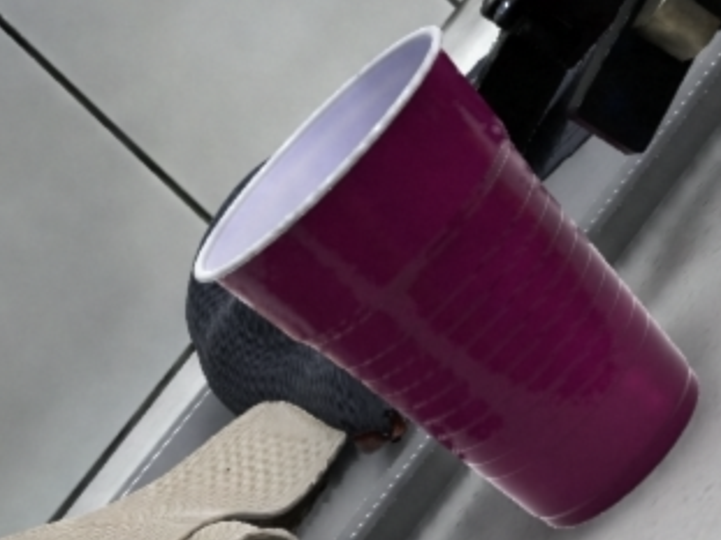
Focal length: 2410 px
Is point (423, 89) located more distant from the camera compared to point (235, 140)?
A) No B) Yes
A)
Could you figure out which of point (267, 534) and the magenta plastic cup @ (515, 388) is farther away?
A) point (267, 534) B) the magenta plastic cup @ (515, 388)
A)
If you measured straight from point (399, 123) to point (214, 98) with a ruler, what would you get?
A) 239 mm B) 650 mm C) 394 mm
B)
distance camera point (214, 98)
A) 1243 mm B) 2521 mm
A)
Which object, point (457, 341) or point (22, 460), has more distance to the camera?
A) point (457, 341) B) point (22, 460)
B)
Tell me the distance between the magenta plastic cup @ (515, 388) and point (457, 341).
A) 20 mm B) 42 mm
A)
How far would I have to move to get from point (22, 460) to point (423, 89) in a straight line?
A) 1069 mm B) 587 mm C) 1946 mm
B)
